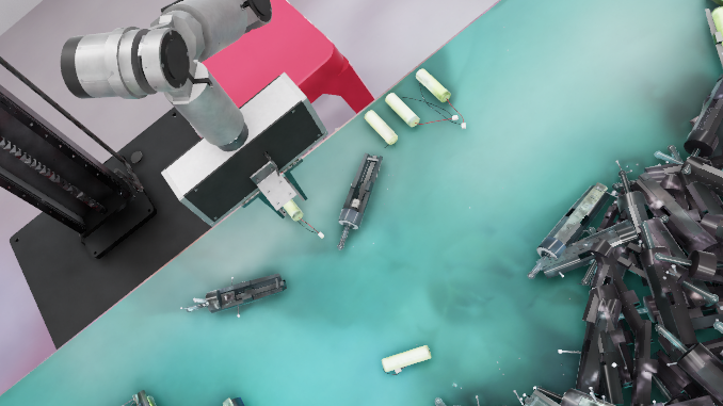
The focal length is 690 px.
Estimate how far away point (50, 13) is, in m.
2.349
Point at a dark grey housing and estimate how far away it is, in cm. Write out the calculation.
Pixel: (593, 205)
Endpoints: (543, 259), (605, 186)
Size in pixels = sqrt((605 - 543)^2 + (259 - 186)^2) = 96 px
True size: about 10.3 cm
Depth = focal length * true size / size in pixels = 690 * 10.3 / 96 = 74.0 cm
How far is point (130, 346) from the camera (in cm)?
88.5
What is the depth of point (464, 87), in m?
0.846
